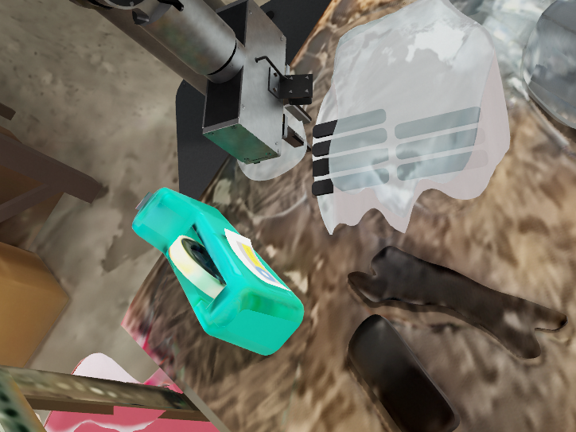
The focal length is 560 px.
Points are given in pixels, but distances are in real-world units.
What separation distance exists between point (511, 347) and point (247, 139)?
28.9cm

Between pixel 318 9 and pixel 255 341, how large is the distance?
958 millimetres

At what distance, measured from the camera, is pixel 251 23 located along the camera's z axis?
53.7 cm

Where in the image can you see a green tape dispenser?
(224, 260)

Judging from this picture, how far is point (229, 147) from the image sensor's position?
1.751 ft

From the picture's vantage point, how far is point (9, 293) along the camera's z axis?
1802mm

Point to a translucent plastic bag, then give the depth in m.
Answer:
(384, 91), 0.590 m

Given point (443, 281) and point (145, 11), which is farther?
point (443, 281)

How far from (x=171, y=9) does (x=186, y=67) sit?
22.89 inches

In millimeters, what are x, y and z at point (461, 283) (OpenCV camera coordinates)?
(155, 60, 512)

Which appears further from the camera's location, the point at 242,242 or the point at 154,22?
the point at 242,242

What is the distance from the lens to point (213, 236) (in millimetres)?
572

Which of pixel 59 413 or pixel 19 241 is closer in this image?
pixel 59 413

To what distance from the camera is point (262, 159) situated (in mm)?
555

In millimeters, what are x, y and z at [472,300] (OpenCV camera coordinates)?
(162, 73, 504)

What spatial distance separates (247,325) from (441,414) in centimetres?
18.0

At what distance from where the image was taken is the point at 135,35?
0.92 meters

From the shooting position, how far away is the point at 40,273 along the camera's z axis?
201.3 cm

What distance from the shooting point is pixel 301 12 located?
130.9 cm
